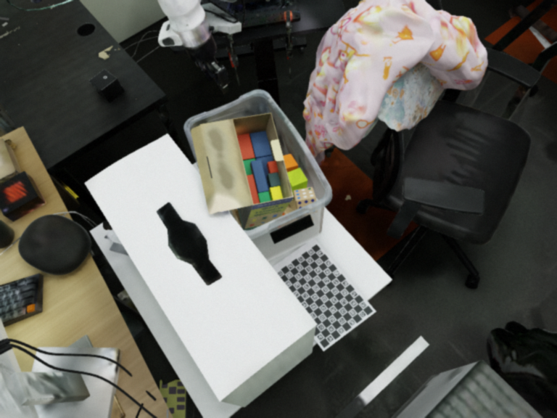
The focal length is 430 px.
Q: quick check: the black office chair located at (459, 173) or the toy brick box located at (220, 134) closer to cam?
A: The toy brick box.
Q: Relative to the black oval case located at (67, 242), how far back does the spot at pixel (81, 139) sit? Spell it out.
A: One foot.
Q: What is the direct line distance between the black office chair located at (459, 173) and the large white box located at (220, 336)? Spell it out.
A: Four feet.
